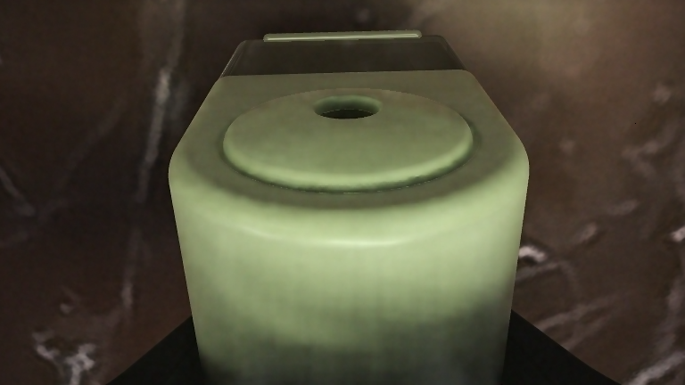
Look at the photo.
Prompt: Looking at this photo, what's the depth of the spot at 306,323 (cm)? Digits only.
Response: 6.5

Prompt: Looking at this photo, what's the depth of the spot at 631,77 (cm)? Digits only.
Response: 16.1

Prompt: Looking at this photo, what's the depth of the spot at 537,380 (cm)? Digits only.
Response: 7.9

